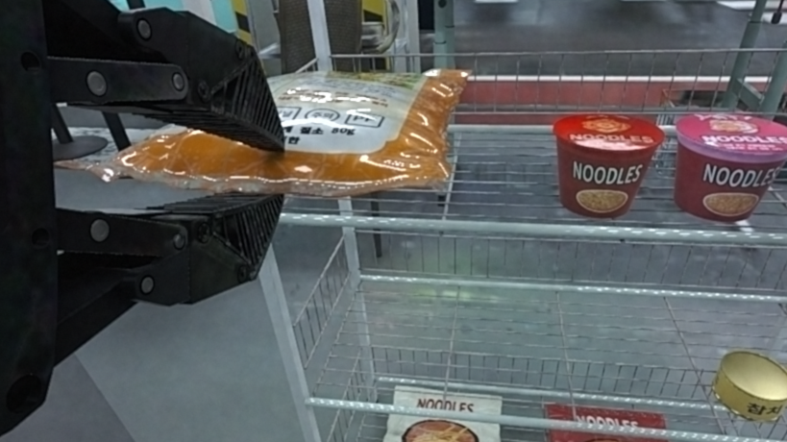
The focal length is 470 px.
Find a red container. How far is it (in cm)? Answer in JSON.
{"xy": [750, 149], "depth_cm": 37.0}
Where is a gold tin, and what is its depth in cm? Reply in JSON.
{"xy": [749, 396], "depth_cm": 53.5}
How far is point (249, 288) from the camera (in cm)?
129.8
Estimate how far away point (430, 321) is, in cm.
116.6
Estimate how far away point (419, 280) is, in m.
0.784
